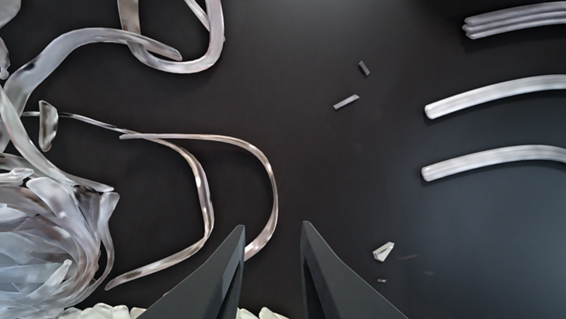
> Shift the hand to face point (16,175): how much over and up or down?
12.3 centimeters to the left, 2.2 centimeters up
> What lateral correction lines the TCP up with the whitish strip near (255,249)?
1.4 centimeters to the left
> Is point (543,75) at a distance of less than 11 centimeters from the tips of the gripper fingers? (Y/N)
N
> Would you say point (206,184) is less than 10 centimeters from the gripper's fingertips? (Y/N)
Y
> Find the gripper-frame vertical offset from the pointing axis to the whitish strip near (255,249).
4.7 centimeters down
